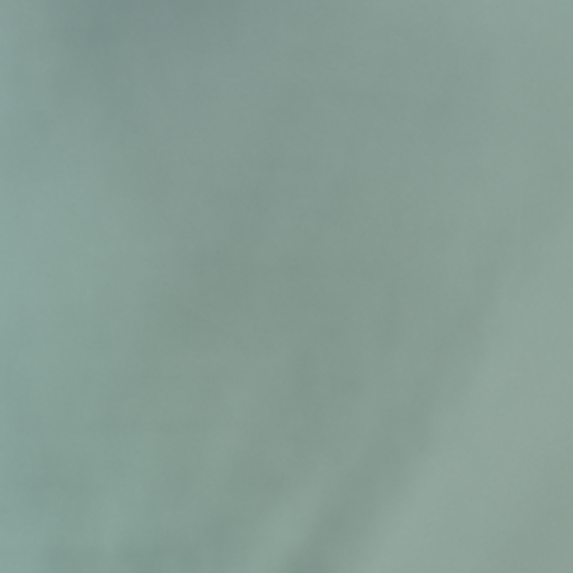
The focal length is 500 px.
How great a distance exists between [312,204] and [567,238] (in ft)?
0.28

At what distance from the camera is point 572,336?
15.0cm

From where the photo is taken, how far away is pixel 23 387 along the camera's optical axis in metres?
0.11

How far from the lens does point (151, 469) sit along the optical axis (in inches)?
4.75

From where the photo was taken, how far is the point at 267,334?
126 millimetres

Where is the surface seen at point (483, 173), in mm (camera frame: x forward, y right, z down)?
(139, 58, -34)

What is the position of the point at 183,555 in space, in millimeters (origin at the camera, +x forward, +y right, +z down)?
(124, -27, 75)

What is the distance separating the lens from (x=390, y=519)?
138 millimetres

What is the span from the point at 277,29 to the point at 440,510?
0.476ft

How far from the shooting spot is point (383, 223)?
5.20 inches

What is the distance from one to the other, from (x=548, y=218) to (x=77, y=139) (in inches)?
5.37

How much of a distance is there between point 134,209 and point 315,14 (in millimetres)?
74

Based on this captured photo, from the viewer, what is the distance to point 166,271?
0.393 ft

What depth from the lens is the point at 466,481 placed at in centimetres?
14.3

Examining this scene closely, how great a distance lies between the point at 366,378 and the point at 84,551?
0.09m

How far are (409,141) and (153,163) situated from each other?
68mm

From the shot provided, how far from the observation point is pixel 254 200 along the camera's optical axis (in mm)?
124

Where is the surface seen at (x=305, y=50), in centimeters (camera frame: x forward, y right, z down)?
(12.6, 0.8, -6.3)
